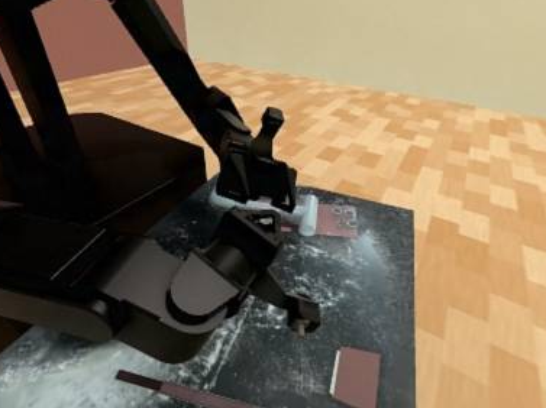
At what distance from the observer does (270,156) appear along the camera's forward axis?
46.2cm

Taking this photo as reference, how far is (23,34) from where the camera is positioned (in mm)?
528

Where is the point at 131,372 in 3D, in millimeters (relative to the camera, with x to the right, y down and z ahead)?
(-186, 209, 350)

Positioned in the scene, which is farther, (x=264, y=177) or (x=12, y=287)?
(x=264, y=177)

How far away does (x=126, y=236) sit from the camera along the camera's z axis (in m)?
0.239

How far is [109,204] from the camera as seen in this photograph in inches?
22.38

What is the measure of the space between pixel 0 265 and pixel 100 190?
45.1 centimetres

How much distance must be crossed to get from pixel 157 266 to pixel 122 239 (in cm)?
4.2

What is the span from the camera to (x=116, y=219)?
558mm

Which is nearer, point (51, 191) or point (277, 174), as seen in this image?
point (277, 174)

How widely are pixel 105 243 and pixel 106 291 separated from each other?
0.066m

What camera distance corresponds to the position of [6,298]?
0.662 ft

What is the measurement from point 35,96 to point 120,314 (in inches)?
25.05

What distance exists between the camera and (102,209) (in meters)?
0.556

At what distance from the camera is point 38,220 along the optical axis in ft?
0.810

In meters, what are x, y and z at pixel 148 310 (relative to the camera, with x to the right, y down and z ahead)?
(-0.093, 0.075, 0.199)

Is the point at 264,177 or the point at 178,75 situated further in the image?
the point at 178,75

